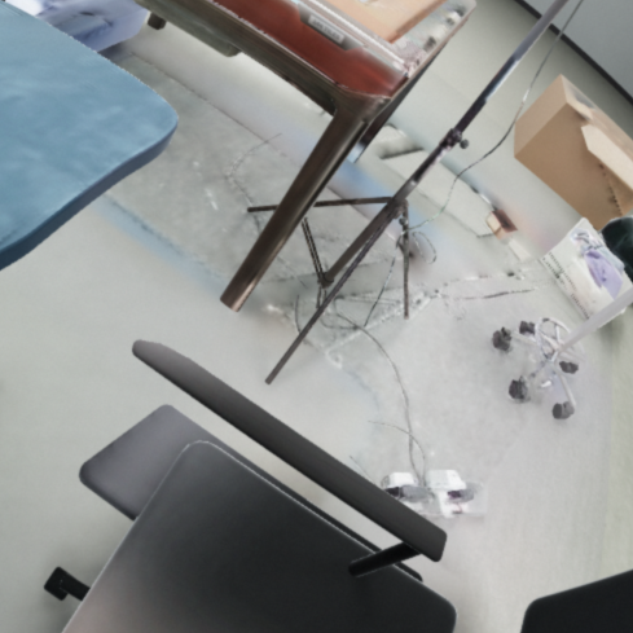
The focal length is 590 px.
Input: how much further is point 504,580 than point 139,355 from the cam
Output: Roughly 86.3 cm.
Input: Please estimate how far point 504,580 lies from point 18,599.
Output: Roughly 120.1 cm.
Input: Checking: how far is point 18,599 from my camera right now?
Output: Roughly 85.6 cm.
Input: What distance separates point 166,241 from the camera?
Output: Roughly 148.2 cm.
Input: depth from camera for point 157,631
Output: Roughly 55.6 cm.
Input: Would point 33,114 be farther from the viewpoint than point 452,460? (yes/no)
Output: No.
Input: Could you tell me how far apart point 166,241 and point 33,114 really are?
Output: Roughly 100.3 cm.
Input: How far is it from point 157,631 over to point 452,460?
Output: Roughly 114.5 cm.
